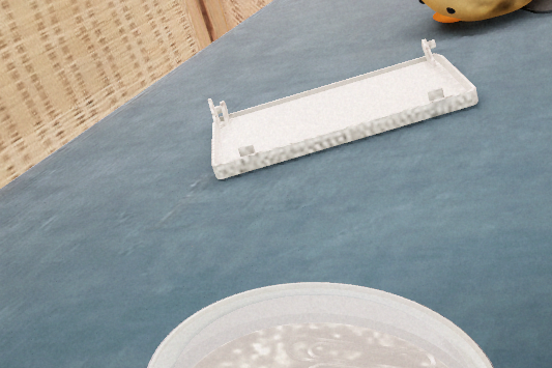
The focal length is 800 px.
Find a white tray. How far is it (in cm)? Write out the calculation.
Position in the image: (238, 134)
Opposite edges: (212, 139), (457, 69)
Size in pixels = √((457 - 212)² + (139 - 69)²) = 255 px
Physical size ≈ 14.7 cm
Depth = focal length × physical size / size in pixels = 800 × 14.7 / 255 = 46.1 cm
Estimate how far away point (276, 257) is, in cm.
32.1
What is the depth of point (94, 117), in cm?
97.6
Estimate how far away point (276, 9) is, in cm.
77.6
